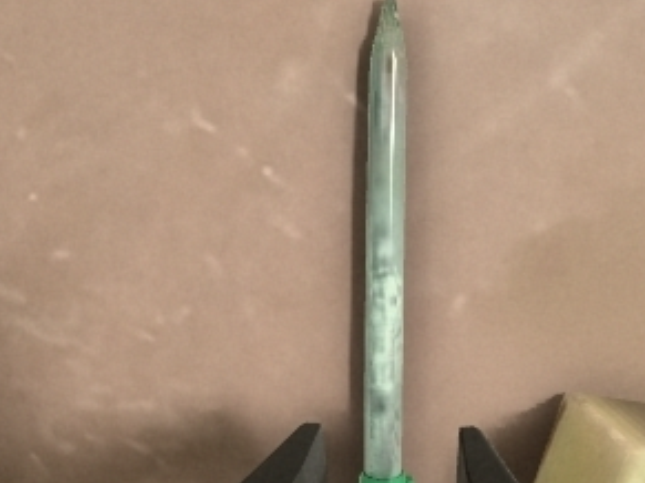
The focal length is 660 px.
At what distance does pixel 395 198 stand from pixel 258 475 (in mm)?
63

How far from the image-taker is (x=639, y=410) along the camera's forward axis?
0.403ft

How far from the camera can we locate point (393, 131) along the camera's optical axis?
12.5cm

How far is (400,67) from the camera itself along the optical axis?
4.91 inches

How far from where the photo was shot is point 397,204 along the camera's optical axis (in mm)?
127

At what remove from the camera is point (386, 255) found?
0.415ft

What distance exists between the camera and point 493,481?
0.078m

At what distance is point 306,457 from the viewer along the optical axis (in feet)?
0.293

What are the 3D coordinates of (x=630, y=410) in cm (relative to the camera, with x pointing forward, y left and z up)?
(12.2, -6.2, -3.6)

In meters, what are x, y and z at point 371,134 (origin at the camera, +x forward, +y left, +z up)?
(0.127, -0.009, 0.021)

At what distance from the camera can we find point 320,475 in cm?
10.1
